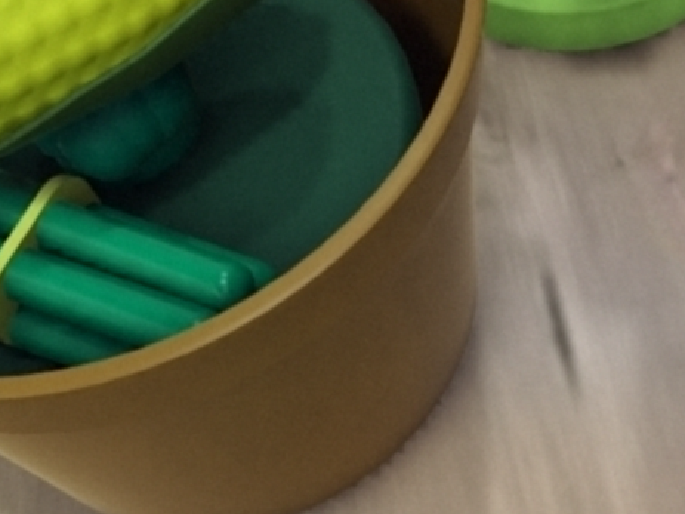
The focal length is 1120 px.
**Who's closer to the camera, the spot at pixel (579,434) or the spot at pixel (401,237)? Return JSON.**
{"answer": "spot at pixel (401,237)"}

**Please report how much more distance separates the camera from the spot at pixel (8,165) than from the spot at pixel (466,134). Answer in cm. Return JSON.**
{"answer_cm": 4.2}

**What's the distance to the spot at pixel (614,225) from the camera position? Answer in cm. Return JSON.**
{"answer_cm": 25.3}

